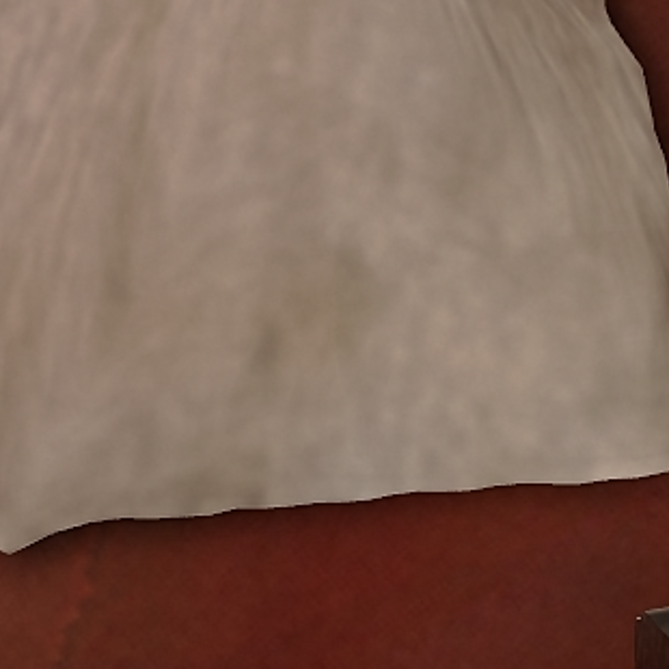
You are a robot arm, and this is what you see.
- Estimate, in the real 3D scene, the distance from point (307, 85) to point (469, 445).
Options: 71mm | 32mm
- 71mm
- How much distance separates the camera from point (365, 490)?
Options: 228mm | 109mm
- 228mm
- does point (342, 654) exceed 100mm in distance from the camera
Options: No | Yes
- Yes
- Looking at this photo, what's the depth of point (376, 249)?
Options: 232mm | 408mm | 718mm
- 232mm
